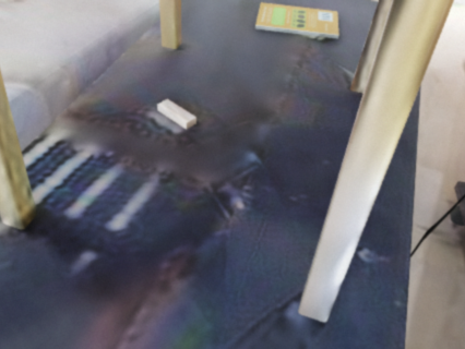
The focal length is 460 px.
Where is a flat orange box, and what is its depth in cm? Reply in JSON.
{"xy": [284, 24], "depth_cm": 108.4}
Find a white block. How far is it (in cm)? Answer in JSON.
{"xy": [176, 111], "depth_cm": 80.6}
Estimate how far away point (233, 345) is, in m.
0.519
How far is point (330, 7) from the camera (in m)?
1.188
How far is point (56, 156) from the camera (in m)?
0.731
